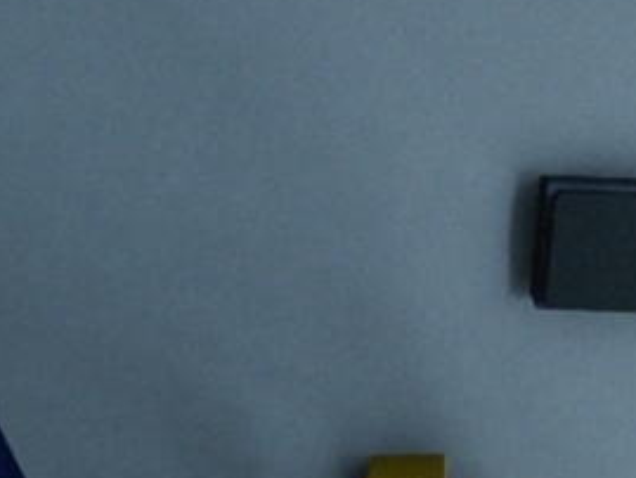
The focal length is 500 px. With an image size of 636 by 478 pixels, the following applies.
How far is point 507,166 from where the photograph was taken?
0.275 ft

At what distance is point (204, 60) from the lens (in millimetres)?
92

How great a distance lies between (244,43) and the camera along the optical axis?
0.292 ft

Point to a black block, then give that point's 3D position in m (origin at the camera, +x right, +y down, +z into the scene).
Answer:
[608, 254], at (0.051, 0.003, 0.076)

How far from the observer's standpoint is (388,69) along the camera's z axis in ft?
0.275

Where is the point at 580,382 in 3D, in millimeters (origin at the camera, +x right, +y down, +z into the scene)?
(55, 29, 94)

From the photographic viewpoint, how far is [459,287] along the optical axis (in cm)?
9.4

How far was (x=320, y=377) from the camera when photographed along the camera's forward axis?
0.108m

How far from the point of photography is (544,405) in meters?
0.098

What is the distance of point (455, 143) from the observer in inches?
3.34
